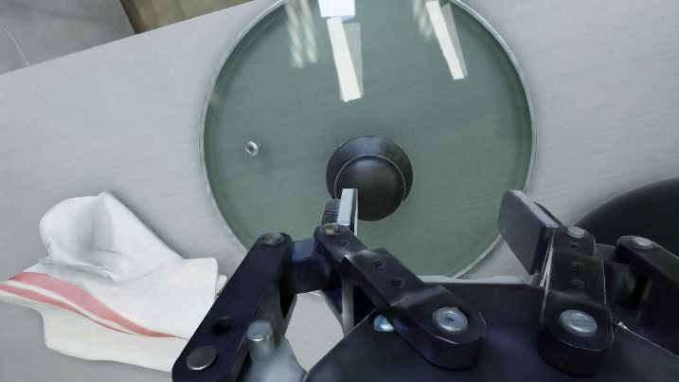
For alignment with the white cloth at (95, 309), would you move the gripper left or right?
Left.
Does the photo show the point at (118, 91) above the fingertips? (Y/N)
Y.
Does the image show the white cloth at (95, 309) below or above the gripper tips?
Below.
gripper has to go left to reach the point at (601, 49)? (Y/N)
N.
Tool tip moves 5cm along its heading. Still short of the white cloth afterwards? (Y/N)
N.
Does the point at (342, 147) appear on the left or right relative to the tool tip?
Left.
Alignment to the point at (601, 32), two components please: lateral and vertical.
12.9cm to the right; 7.3cm up.
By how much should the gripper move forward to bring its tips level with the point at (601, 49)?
Roughly 10.7cm.
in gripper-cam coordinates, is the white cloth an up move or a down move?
Down.
